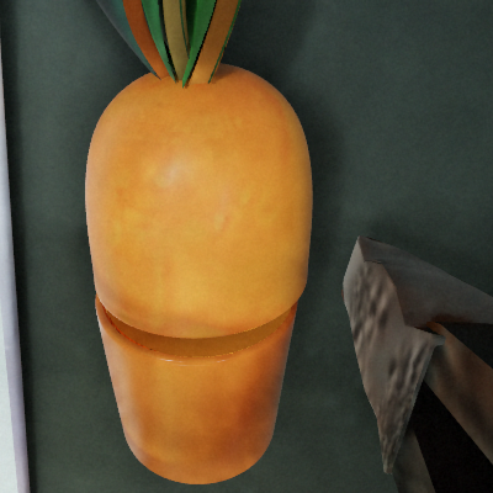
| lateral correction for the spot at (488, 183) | Right. |
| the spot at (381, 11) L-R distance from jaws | 1.5 inches right. |
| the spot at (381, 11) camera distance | 3.4 inches. |
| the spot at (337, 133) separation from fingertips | 1.8 inches. |
